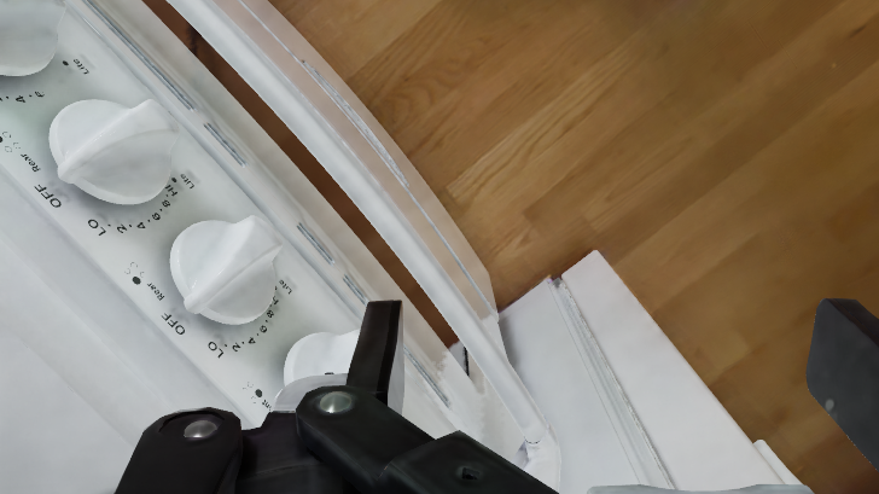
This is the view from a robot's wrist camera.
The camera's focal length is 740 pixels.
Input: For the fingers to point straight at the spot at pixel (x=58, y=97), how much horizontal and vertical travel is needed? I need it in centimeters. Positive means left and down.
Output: +20.8, -2.5
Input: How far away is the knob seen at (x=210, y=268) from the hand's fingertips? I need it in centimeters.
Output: 20.2
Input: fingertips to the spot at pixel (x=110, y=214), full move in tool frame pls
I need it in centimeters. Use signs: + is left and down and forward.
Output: +17.9, +2.1, +15.0
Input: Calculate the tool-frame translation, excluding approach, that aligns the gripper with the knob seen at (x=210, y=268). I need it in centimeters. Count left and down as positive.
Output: +13.7, +4.3
